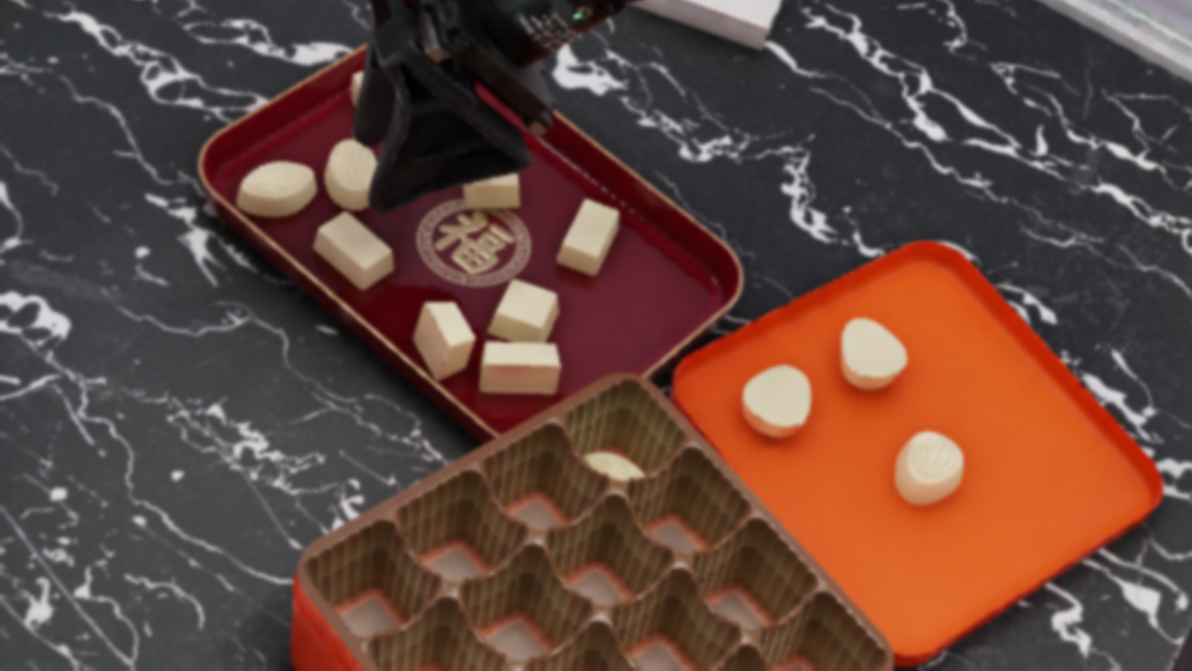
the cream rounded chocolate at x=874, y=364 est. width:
1.3 in.
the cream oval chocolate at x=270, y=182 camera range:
38.1 in.
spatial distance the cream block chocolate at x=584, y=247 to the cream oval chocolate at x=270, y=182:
6.1 in.
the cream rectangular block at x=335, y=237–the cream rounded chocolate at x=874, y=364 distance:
10.4 in.
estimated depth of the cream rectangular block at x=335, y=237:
37.6 in.
